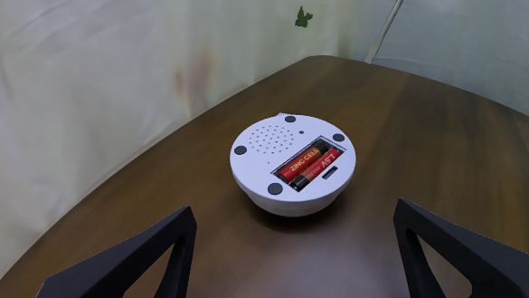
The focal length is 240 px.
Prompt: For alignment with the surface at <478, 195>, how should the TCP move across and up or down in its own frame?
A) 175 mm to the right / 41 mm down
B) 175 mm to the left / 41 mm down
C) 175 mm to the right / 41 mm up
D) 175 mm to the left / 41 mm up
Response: A)

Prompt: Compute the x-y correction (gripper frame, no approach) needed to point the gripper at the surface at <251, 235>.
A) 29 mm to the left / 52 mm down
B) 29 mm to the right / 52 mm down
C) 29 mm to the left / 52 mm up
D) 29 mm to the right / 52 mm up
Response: A)

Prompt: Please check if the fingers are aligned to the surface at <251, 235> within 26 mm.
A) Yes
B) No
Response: B)

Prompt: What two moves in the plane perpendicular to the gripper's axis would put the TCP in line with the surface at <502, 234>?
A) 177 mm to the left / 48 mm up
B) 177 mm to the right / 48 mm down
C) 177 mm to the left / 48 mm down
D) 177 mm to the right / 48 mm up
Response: B)

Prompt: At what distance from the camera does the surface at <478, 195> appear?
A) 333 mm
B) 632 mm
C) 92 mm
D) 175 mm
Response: D)

